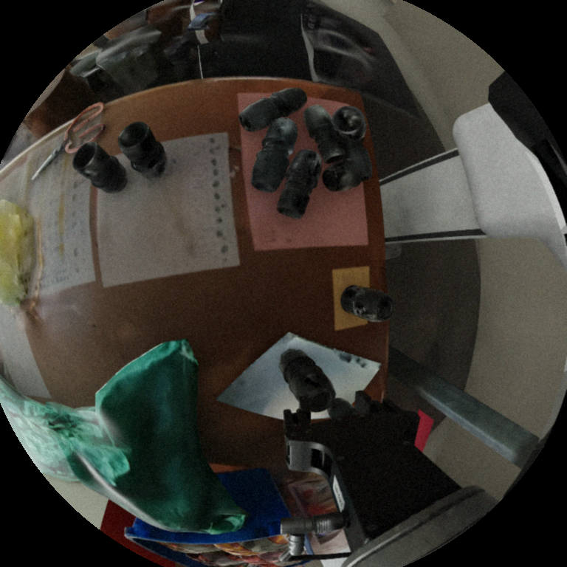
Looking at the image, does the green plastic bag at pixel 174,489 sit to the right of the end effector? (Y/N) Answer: N
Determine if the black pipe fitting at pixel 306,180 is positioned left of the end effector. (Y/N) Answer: Y
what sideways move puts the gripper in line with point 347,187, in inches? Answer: right by 2.0 in
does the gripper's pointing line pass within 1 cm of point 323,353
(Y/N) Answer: N
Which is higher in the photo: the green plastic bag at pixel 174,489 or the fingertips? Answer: the fingertips
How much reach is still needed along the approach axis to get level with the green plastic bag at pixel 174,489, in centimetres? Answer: ~1.5 cm
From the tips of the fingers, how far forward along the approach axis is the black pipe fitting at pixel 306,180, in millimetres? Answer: ~53 mm
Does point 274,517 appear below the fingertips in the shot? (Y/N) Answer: Y
